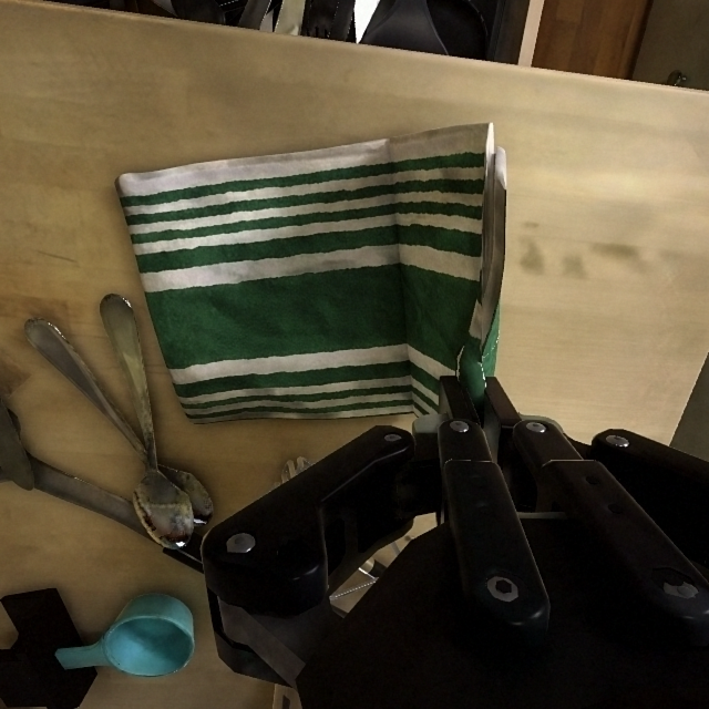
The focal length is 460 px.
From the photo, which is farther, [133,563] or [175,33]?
[133,563]

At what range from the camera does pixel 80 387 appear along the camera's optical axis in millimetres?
317

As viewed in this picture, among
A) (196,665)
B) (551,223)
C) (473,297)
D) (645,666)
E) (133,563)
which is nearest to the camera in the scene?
(645,666)

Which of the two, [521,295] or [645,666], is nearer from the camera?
[645,666]

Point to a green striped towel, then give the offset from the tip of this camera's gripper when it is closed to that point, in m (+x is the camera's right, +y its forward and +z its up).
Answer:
[284, 308], offset (-0.086, 0.133, 0.047)

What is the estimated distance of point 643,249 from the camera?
303 mm

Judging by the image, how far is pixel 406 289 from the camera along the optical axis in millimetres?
295

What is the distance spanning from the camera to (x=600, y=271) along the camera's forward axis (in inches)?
12.10

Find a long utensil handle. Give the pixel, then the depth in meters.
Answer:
(71, 489), 0.348 meters

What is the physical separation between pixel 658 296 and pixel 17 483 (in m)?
0.472

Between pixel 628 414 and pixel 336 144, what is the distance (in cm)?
28.7

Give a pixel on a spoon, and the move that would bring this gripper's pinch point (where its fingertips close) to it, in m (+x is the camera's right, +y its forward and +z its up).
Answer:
[39,335], offset (-0.244, 0.130, 0.030)

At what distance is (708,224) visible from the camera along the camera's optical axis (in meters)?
0.299

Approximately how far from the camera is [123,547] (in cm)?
37.6

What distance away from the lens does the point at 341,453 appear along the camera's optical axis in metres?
0.111

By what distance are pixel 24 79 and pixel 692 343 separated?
452mm

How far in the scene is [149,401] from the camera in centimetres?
32.1

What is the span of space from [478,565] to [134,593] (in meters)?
0.420

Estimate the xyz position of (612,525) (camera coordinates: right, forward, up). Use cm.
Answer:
(4.4, 7.9, -2.9)

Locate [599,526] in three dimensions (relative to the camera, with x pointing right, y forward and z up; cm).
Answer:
(4.2, 7.9, -3.0)

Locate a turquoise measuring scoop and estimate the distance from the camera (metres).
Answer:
[165, 646], 0.407 metres
